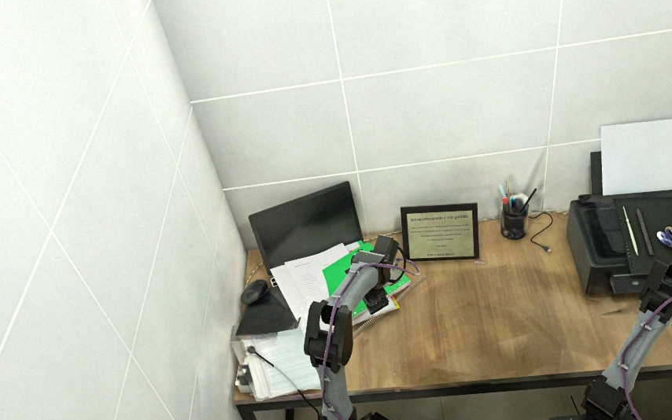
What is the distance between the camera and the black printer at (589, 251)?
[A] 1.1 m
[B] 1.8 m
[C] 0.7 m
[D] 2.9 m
B
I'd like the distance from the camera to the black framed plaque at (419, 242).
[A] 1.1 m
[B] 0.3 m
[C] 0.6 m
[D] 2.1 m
D
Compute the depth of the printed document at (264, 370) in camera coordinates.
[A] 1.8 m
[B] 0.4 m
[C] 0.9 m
A
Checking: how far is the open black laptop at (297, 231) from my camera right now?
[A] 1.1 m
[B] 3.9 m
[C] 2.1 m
C
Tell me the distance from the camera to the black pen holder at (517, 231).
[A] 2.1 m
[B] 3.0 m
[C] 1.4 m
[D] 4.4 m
A
